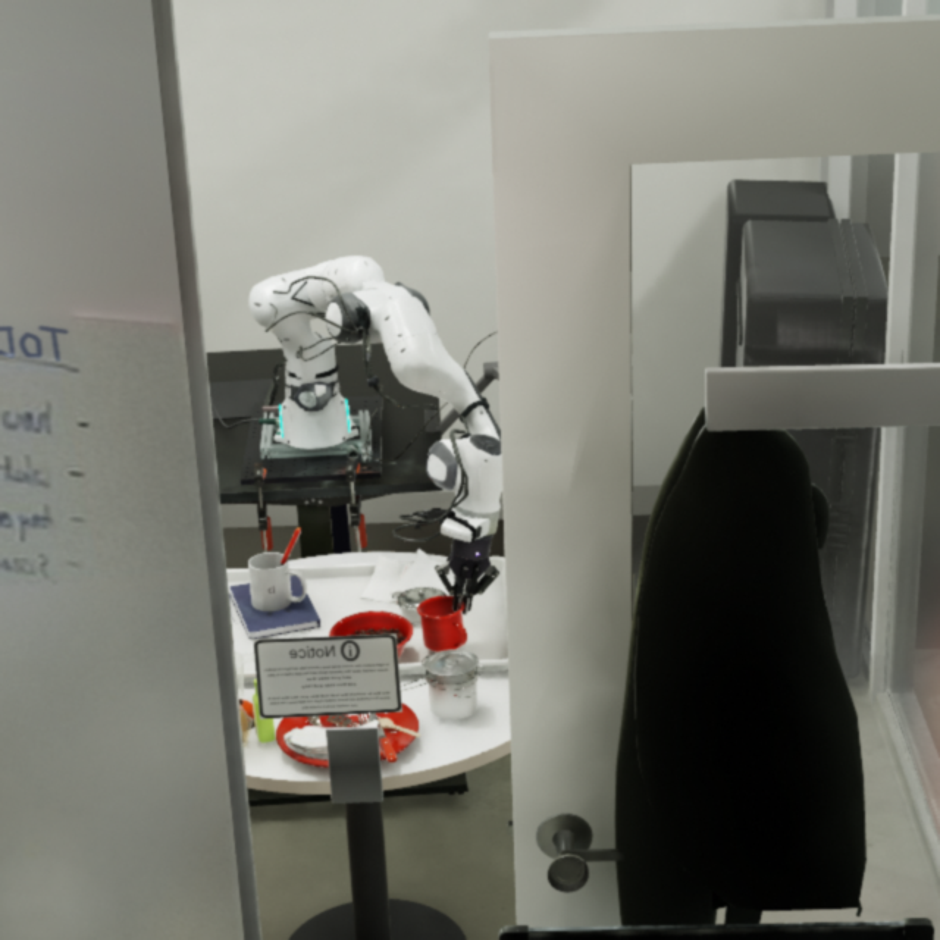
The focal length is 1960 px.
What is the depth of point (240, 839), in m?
2.68
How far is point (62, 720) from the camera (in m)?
2.62
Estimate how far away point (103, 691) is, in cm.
259.9
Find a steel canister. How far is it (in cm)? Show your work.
Position in the image: (450, 699)
Opposite edges: (430, 703), (477, 696)
Apparent span = √((477 - 430)² + (703 - 696)²) = 48 px
Actual span ≈ 8.8 cm
Distance from the camera = focal length × actual span / apparent span = 1960 × 8.8 / 48 = 359.3 cm
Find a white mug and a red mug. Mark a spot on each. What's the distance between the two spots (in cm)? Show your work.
White mug: pixel (270, 588), depth ≈ 393.8 cm
Red mug: pixel (439, 608), depth ≈ 382.5 cm
Gap in the image plane ≈ 34.3 cm
Depth gap = 393.8 - 382.5 = 11.3 cm
Total distance = √(gap in the image plane² + depth gap²) = √(34.3² + 11.3²) = 36.1 cm
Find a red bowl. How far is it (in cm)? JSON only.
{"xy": [359, 623], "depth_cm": 384.8}
